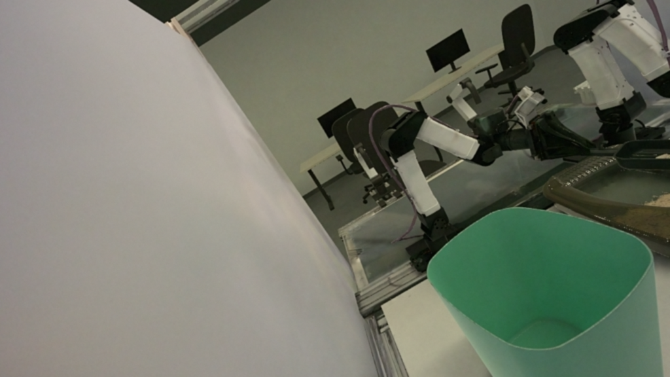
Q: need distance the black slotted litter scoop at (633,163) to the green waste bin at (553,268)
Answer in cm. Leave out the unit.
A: 28.4
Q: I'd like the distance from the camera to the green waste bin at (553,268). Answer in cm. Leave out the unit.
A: 43.8
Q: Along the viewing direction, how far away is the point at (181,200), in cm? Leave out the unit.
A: 30.3
